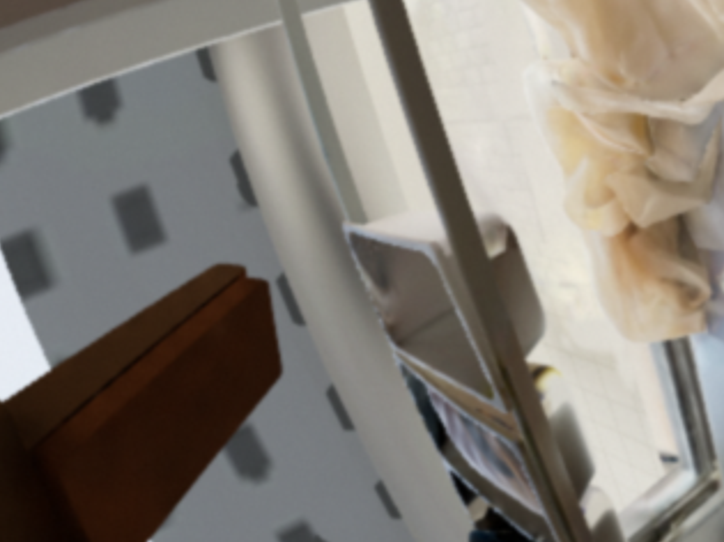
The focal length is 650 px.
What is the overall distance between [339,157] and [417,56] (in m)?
0.251

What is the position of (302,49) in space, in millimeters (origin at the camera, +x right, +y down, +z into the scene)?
(-65, -212, 617)

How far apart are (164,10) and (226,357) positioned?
644mm

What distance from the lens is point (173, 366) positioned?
0.056m

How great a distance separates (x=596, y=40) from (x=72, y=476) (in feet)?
2.164

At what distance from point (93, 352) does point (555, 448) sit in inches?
18.24

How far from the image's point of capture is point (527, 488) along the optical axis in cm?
50.1

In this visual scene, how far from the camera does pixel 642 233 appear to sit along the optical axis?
0.690 m

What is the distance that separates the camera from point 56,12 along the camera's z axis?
0.572 metres

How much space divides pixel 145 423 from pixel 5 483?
14mm

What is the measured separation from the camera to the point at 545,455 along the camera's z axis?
0.468 m

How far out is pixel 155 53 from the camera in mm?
624

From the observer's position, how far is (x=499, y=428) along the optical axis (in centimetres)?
48.4

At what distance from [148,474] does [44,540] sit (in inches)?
0.44

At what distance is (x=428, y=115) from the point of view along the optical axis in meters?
0.408

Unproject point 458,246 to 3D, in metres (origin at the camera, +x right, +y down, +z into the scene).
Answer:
(0.063, -0.016, 0.427)

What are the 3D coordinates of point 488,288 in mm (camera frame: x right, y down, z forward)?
(85, 12, 437)

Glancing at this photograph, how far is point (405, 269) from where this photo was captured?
2.202 feet
